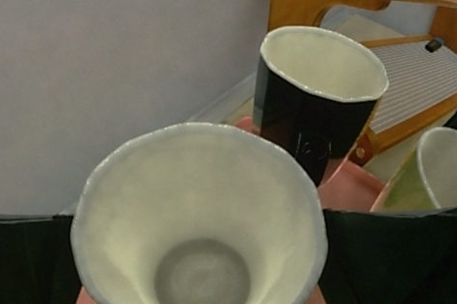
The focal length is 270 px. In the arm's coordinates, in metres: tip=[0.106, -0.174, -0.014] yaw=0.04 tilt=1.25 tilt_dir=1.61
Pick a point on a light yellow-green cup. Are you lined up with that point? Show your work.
Light yellow-green cup: at (210, 250)
Where the gripper would land if lowered vertically: (201, 268)
Gap right in the image ≈ 0.006 m
Gap up in the image ≈ 0.013 m
Image right, in the arm's axes = (cos(yaw), sin(yaw)) = (cos(0.04), sin(0.04)) = (0.999, 0.040)
Image up, in the arm's axes = (-sin(yaw), cos(yaw)) = (-0.040, 0.999)
Move = gap right × image right + gap up × image up = 0.006 × (0.999, 0.040) + 0.013 × (-0.040, 0.999) = (0.005, 0.013) m
New position = tip + move = (0.106, -0.174) + (0.005, 0.013) = (0.111, -0.161) m
Length of the move = √(0.005² + 0.013²) = 0.014 m
Lined up (within 0.02 m)? 0.014 < 0.02, so yes
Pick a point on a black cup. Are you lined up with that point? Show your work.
Black cup: at (332, 108)
Where the gripper would land if lowered vertically: (201, 268)
Gap right in the image ≈ 0.067 m
Gap up in the image ≈ 0.045 m
Image right, in the arm's axes = (cos(yaw), sin(yaw)) = (cos(0.04), sin(0.04)) = (0.999, 0.040)
Image up, in the arm's axes = (-sin(yaw), cos(yaw)) = (-0.040, 0.999)
Move = gap right × image right + gap up × image up = 0.067 × (0.999, 0.040) + 0.045 × (-0.040, 0.999) = (0.065, 0.048) m
New position = tip + move = (0.106, -0.174) + (0.065, 0.048) = (0.171, -0.126) m
Length of the move = √(0.065² + 0.048²) = 0.081 m
Lined up (within 0.02 m)? 0.081 ≥ 0.02, so no
